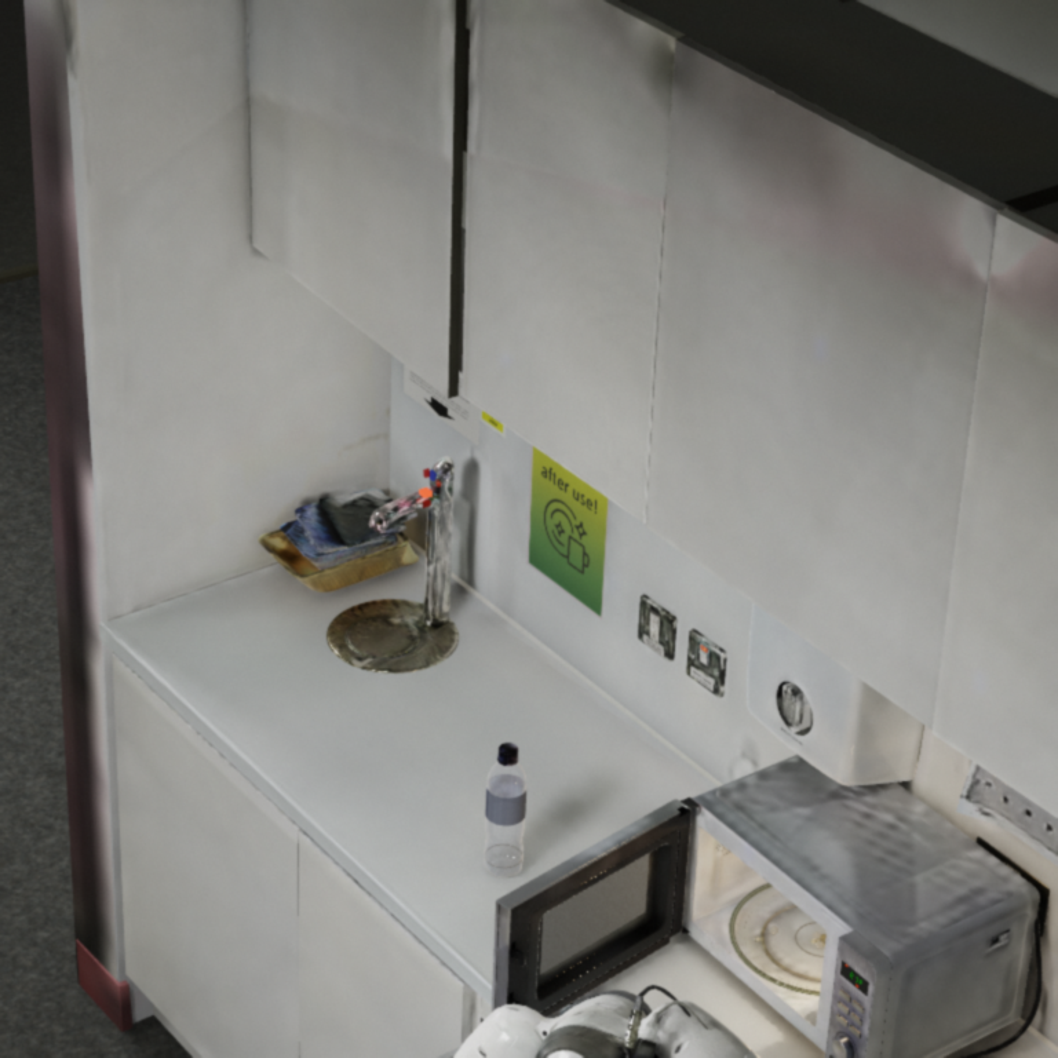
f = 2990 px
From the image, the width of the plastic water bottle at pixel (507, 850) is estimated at 0.06m.
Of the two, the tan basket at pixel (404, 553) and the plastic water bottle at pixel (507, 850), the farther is the tan basket.
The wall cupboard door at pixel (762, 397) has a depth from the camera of 3.85m.
